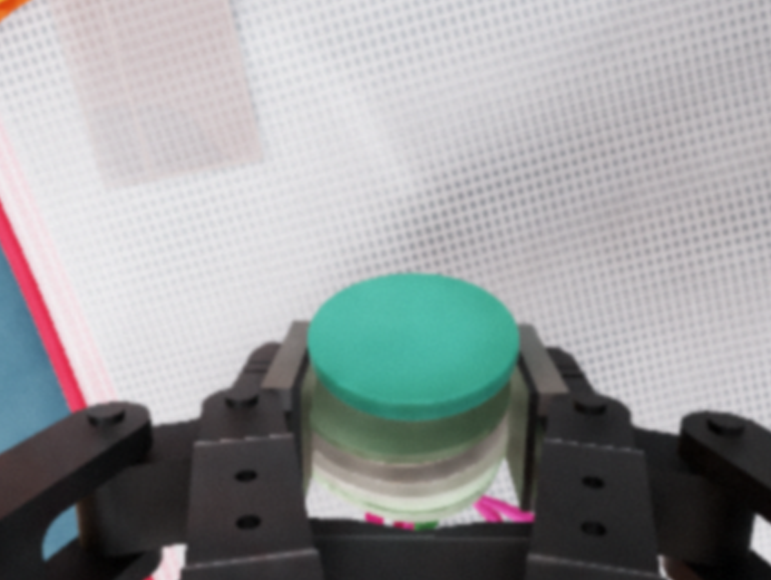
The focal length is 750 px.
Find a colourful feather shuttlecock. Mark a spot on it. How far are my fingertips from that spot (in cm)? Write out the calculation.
Where the fingertips would meet: at (411, 376), depth ≈ 15.3 cm
Colourful feather shuttlecock: at (424, 429), depth ≈ 12.8 cm
Forward = object depth - fingertip depth = 12.8 - 15.3 = -2.5 cm
Right of the fingertips ≈ 0.2 cm
Down from the fingertips ≈ 0.6 cm
Straight-line distance = sqrt(forward^2 + right^2 + down^2) = sqrt((-2.5)^2 + 0.2^2 + 0.6^2) = 2.6 cm
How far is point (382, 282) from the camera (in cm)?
14.5
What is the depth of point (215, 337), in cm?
22.4
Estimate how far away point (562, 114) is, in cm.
20.7
